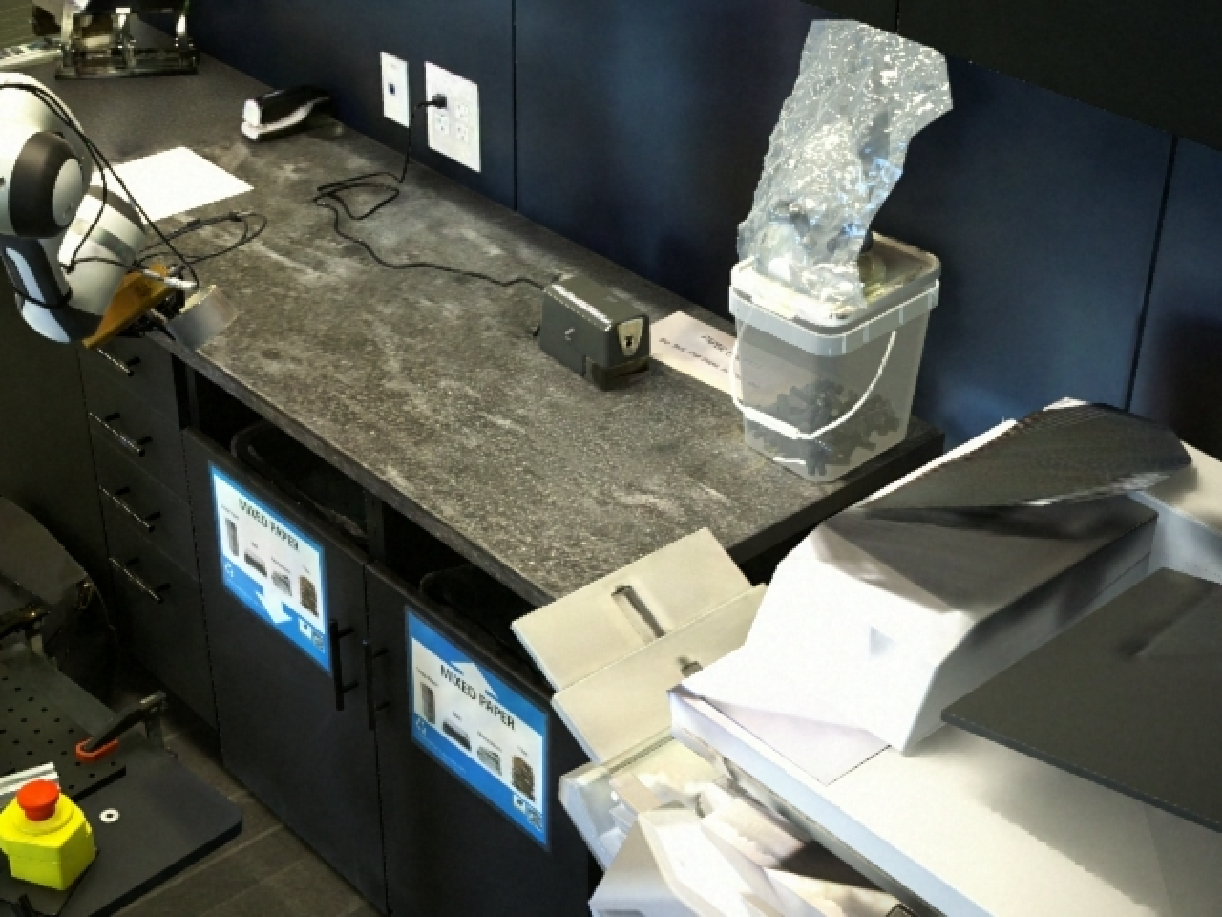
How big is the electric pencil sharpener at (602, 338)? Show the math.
Real size ~ 18.0 cm
Opposite edges: (542, 299), (649, 368)
Size in pixels = sqrt((649 - 542)**2 + (368 - 299)**2) = 127 px
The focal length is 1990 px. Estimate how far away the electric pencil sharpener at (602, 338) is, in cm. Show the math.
Depth = focal length * real size / size in pixels = 1990 * 18.0 / 127 = 282.0 cm
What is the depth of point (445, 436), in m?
2.602
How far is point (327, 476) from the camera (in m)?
3.096
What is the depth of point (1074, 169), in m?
2.315
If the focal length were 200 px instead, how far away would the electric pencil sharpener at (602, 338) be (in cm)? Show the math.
Depth = focal length * real size / size in pixels = 200 * 18.0 / 127 = 28.3 cm
